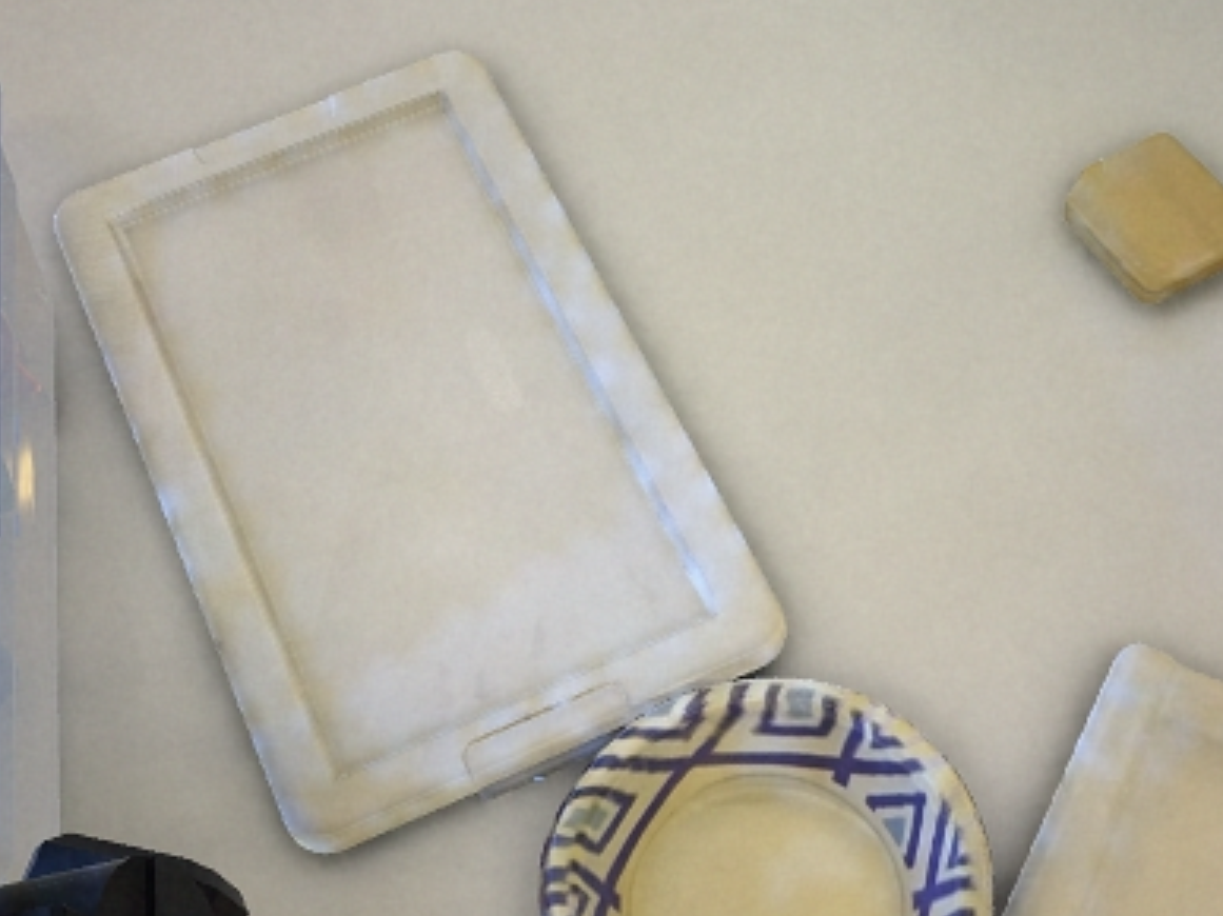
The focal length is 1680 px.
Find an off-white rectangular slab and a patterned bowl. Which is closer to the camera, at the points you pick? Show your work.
Off-white rectangular slab: pixel (456, 462), depth ≈ 68.1 cm
Patterned bowl: pixel (810, 816), depth ≈ 61.8 cm
Comparison: 61.8 < 68.1
Closer: patterned bowl
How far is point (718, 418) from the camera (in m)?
0.69
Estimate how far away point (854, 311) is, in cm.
70.8
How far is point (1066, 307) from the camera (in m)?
0.70
